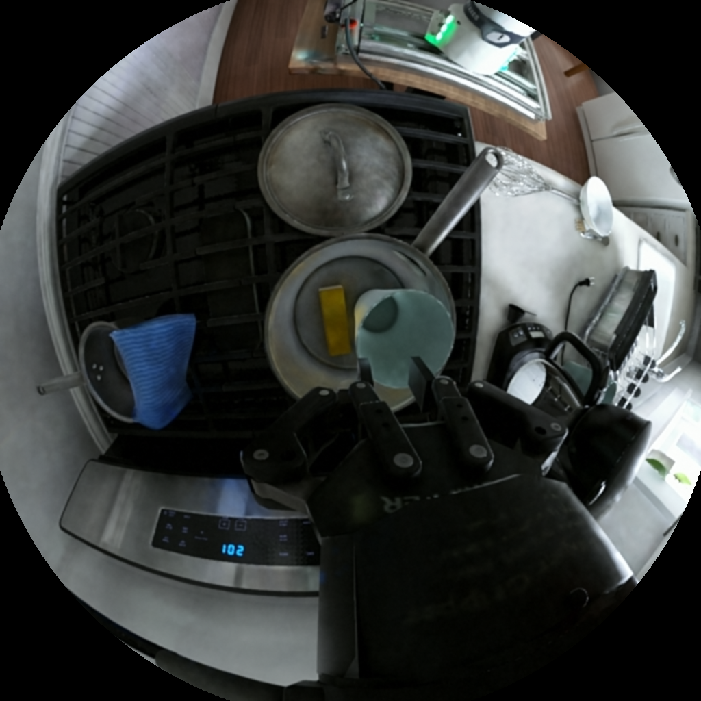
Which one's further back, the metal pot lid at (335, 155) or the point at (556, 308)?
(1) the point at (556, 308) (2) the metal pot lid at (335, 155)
(1)
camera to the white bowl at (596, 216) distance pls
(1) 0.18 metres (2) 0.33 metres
(2)
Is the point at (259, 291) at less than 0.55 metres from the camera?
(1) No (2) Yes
(2)
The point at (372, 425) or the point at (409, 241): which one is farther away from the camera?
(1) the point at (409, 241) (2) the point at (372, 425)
(1)
